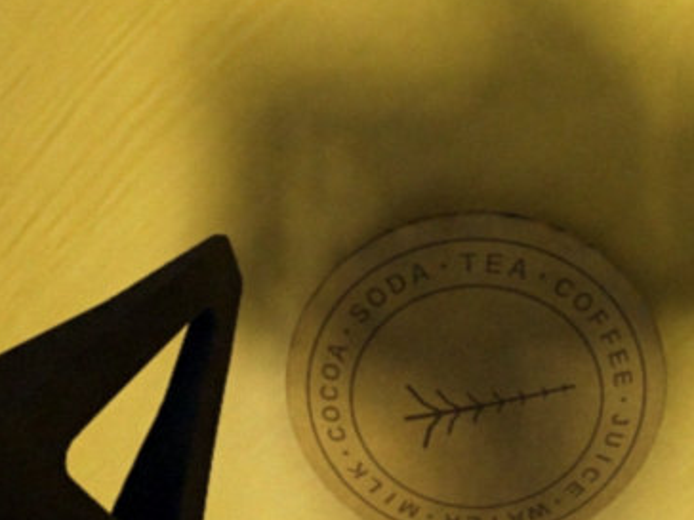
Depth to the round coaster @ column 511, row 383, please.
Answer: Roughly 5.4 inches.
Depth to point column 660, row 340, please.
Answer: Roughly 5.1 inches.
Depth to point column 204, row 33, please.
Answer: Roughly 5.6 inches.
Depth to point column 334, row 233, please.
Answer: Roughly 5.7 inches.
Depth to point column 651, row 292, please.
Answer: Roughly 5.2 inches.
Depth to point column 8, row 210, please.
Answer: Roughly 6.6 inches.
